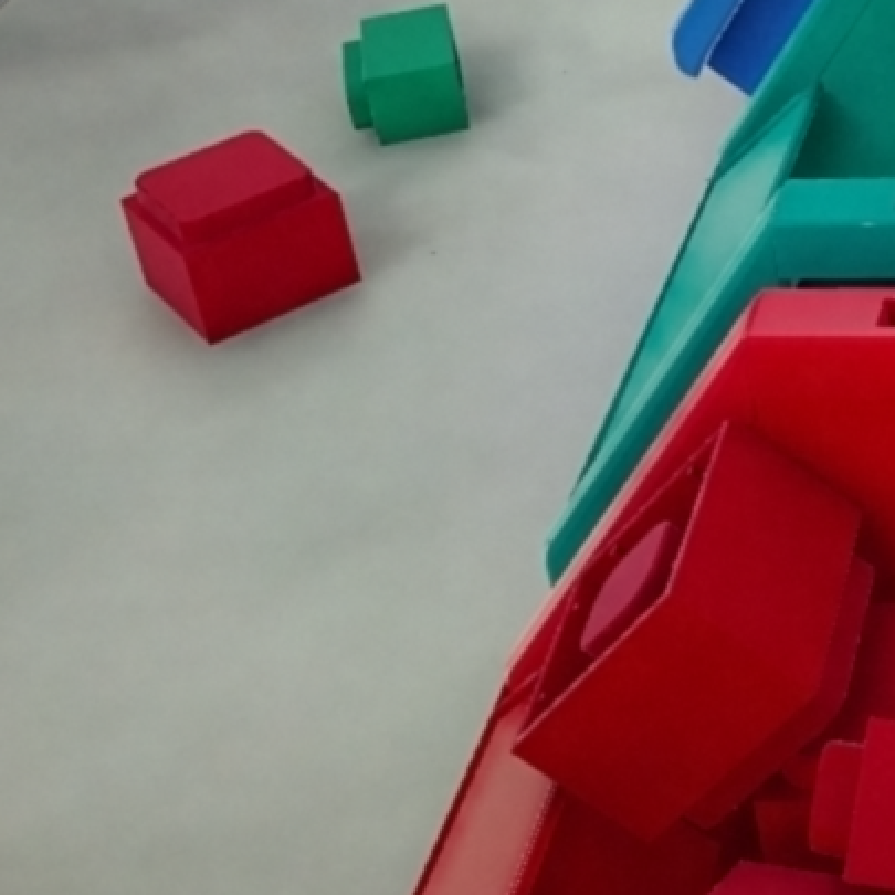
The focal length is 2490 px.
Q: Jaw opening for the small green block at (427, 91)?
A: About 24 millimeters.
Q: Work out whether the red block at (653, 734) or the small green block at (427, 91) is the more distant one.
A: The small green block.
